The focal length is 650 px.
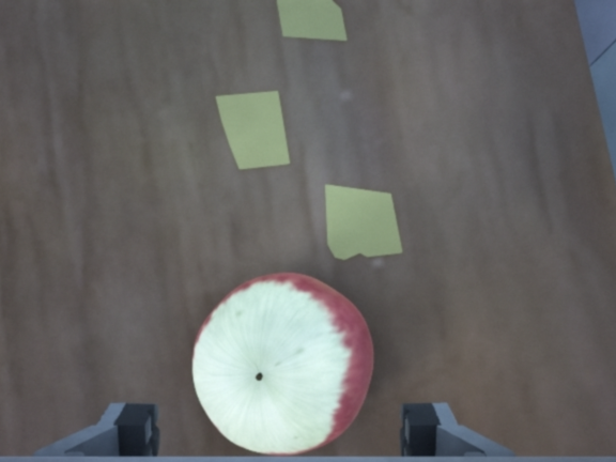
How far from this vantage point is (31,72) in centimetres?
33.3

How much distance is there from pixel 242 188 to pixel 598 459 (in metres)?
0.208

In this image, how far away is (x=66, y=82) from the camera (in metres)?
0.332

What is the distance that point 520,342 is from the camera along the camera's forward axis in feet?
1.016

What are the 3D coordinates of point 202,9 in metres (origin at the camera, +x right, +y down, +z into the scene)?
(-0.055, -0.116, 0.340)

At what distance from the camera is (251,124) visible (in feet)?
1.077

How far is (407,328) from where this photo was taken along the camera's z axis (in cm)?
31.1

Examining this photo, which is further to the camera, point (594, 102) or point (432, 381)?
point (594, 102)

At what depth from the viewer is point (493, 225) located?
32.0cm

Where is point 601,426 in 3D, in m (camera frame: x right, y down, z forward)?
(0.136, 0.091, 0.303)

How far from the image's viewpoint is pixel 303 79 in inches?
13.10

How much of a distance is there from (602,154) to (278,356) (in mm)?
198

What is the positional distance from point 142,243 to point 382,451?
151 mm

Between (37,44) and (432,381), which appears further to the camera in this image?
(37,44)

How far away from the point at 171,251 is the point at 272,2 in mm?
140

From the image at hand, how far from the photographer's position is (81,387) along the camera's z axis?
0.306 meters

